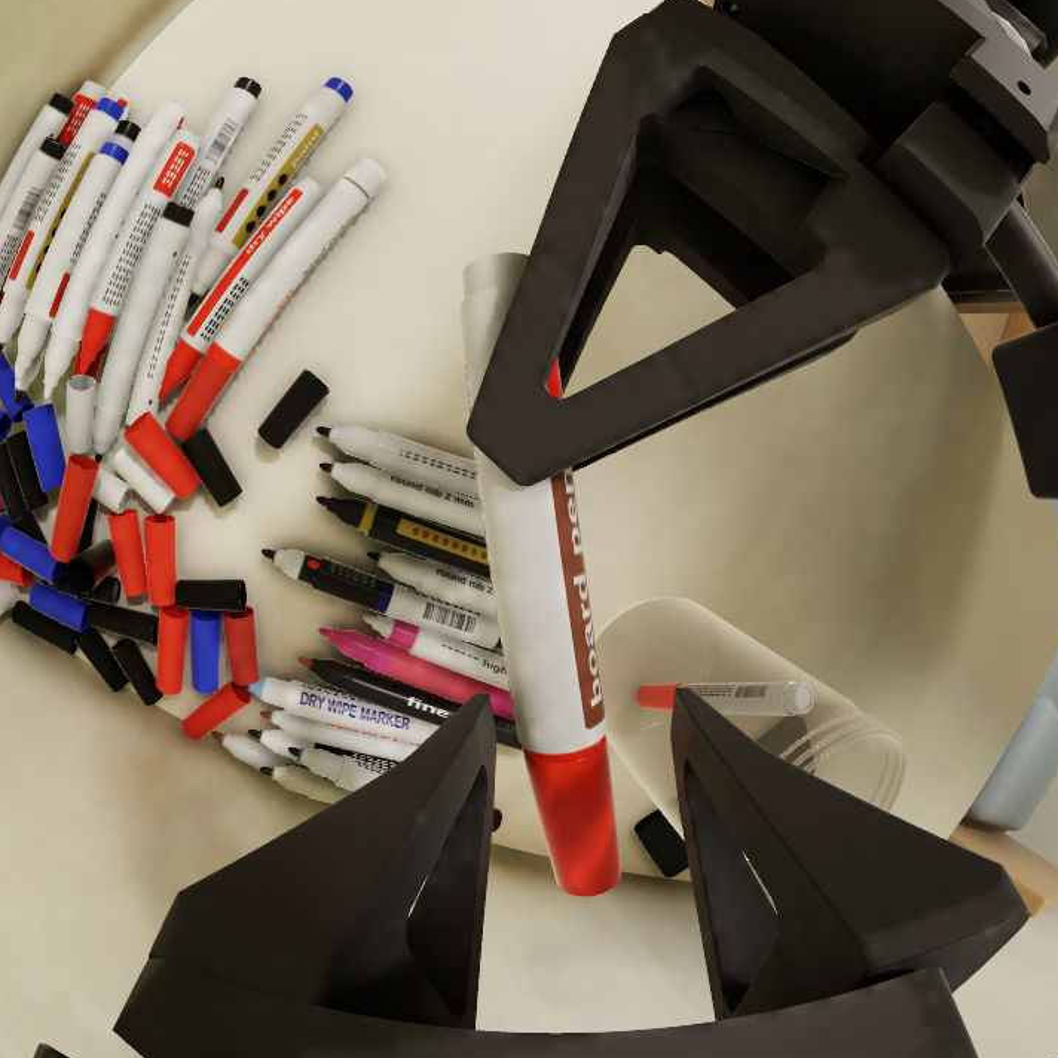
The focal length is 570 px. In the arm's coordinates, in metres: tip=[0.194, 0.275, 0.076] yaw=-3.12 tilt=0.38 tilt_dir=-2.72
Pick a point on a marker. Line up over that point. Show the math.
Marker: pixel (433, 653)
Where the gripper would land: (575, 704)
Gap right in the image ≈ -0.017 m
Gap up in the image ≈ -0.071 m (measured parallel to the ground, though from here the point appears above the landing spot)
Image right, in the arm's axes = (cos(yaw), sin(yaw)) = (cos(-3.12), sin(-3.12)) = (-1.000, -0.022)
Image up, in the arm's axes = (-sin(yaw), cos(yaw)) = (0.022, -1.000)
Move = gap right × image right + gap up × image up = -0.017 × (-1.000, -0.022) + (-0.071) × (0.022, -1.000) = (0.015, 0.071) m
Goal = tip + move = (0.194, 0.275) + (0.015, 0.071) = (0.209, 0.346) m
Length of the move = √(0.015² + 0.071²) = 0.073 m
Already lined up (within 0.02 m)? 0.073 ≥ 0.02, so no
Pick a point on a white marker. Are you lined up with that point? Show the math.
White marker: pixel (343, 198)
Where the gripper would land: (575, 704)
Gap right in the image ≈ -0.046 m
Gap up in the image ≈ 0.155 m
Image right, in the arm's axes = (cos(yaw), sin(yaw)) = (cos(-3.12), sin(-3.12)) = (-1.000, -0.022)
Image up, in the arm's axes = (-sin(yaw), cos(yaw)) = (0.022, -1.000)
Move = gap right × image right + gap up × image up = -0.046 × (-1.000, -0.022) + 0.155 × (0.022, -1.000) = (0.049, -0.154) m
Goal = tip + move = (0.194, 0.275) + (0.049, -0.154) = (0.243, 0.121) m
Length of the move = √(0.049² + (-0.154)²) = 0.162 m
Lined up (within 0.02 m)? 0.162 ≥ 0.02, so no
